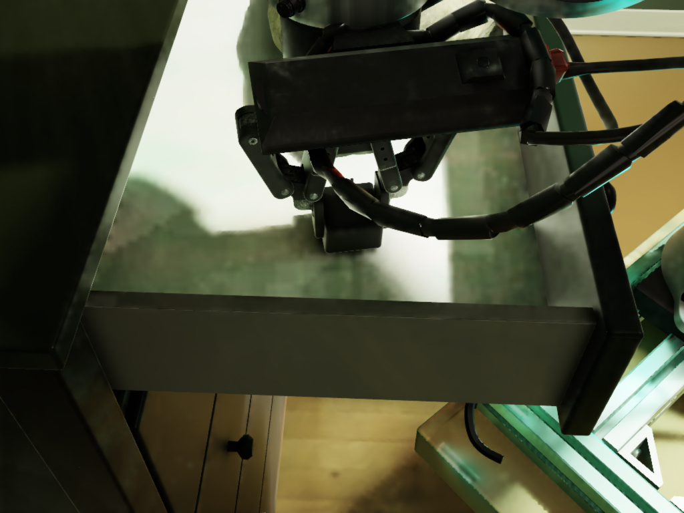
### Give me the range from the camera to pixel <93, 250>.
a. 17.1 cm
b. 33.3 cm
b

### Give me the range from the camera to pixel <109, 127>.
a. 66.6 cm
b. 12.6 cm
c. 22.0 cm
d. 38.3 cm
d

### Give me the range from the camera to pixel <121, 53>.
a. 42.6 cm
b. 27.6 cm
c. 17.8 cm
a

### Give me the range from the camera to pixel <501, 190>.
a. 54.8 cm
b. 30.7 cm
a

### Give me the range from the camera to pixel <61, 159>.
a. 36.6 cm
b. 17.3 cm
a

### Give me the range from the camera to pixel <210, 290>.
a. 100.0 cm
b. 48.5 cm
b

